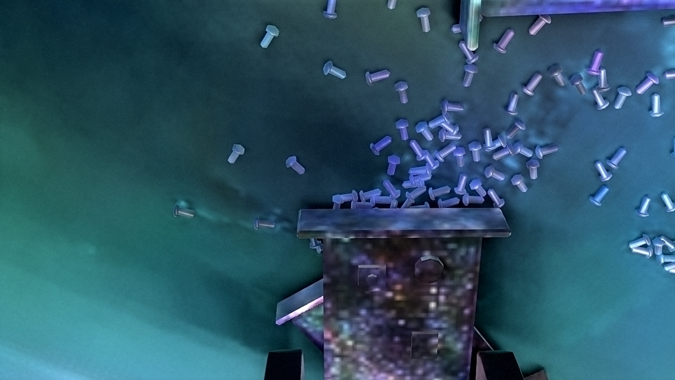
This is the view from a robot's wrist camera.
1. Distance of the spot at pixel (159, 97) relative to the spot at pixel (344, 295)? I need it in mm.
59 mm.
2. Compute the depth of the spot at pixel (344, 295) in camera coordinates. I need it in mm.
163 mm.
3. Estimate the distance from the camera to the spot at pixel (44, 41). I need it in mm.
143 mm.
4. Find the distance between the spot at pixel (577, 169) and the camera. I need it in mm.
161 mm.
